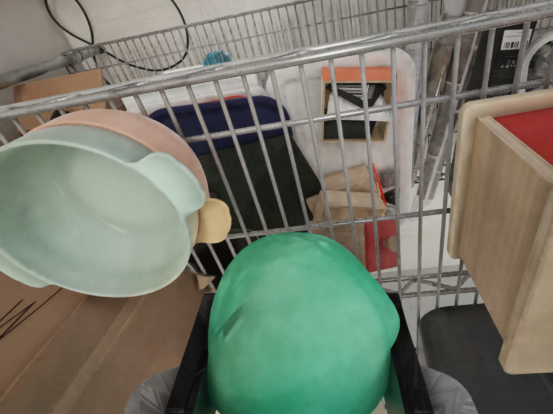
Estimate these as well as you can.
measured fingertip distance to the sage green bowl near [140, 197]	17 centimetres
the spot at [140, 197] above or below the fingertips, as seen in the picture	above
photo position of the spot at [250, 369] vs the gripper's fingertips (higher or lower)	lower
